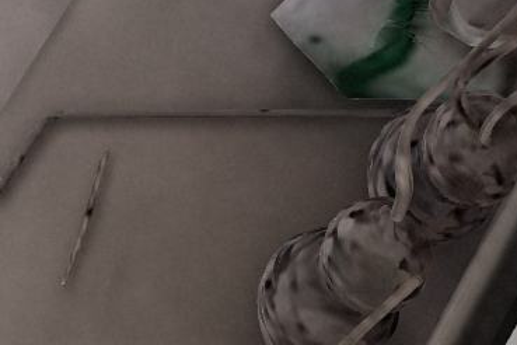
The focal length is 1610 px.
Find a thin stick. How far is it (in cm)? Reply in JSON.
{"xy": [105, 157], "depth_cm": 82.8}
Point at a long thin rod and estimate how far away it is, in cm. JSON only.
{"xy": [167, 112], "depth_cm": 83.8}
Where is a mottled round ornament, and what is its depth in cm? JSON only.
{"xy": [409, 286], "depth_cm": 61.8}
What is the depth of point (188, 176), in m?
0.832
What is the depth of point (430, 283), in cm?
82.3
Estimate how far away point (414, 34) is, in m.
0.851
